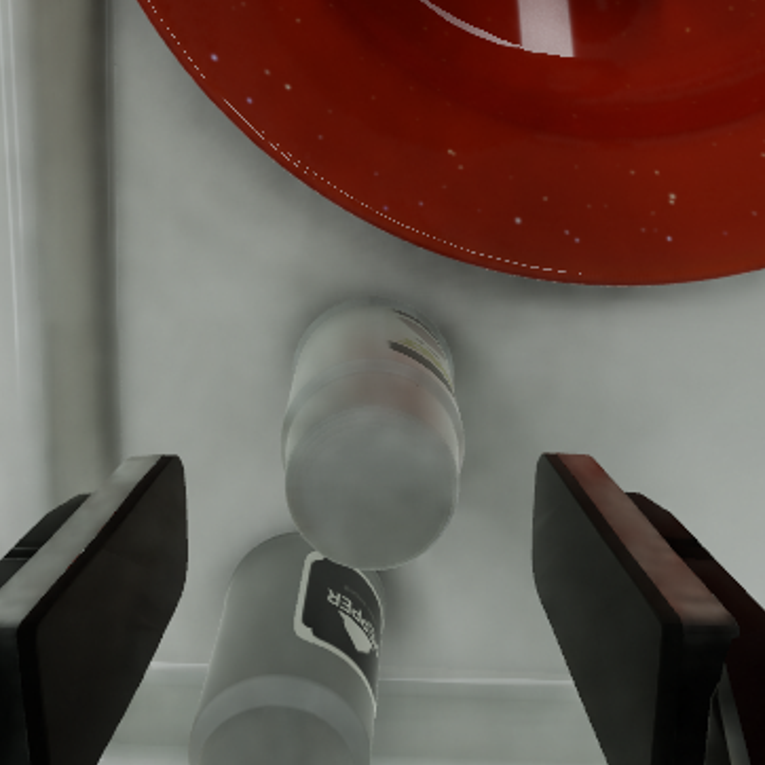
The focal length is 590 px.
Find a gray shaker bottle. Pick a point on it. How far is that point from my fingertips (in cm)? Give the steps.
Where the fingertips would meet: at (357, 508), depth: about 8.9 cm
Gray shaker bottle: at (305, 662), depth: about 12.6 cm
Ahead = object depth - fingertip depth = 12.6 - 8.9 = 3.7 cm
Right of the fingertips: about -1.2 cm
Down from the fingertips: about 4.6 cm
Straight-line distance = sqrt(ahead^2 + right^2 + down^2) = sqrt(3.7^2 + (-1.2)^2 + 4.6^2) = 6.0 cm
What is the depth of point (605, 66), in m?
0.150
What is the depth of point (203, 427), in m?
0.166
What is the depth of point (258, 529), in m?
0.171
